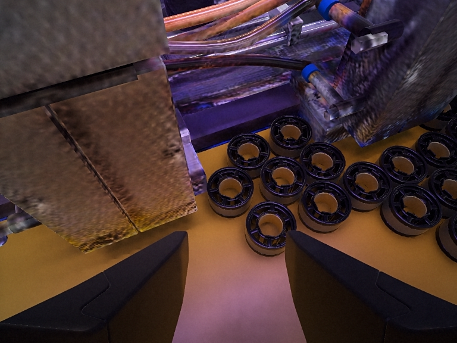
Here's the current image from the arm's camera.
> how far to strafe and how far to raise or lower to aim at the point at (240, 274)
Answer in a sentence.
To aim the arm at the point at (240, 274), jog it 0.003 m to the right and 0.040 m down.
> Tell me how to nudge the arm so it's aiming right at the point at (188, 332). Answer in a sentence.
The horizontal and vertical correction to target the point at (188, 332) is 0.021 m to the left and 0.059 m down.
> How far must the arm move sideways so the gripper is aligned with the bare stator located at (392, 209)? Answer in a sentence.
In the left-right direction, the bare stator located at (392, 209) is displaced from the claw by 0.083 m to the right.
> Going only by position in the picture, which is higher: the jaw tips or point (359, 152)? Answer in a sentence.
In the picture, point (359, 152) appears higher than the jaw tips.
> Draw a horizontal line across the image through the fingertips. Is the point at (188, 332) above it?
No.
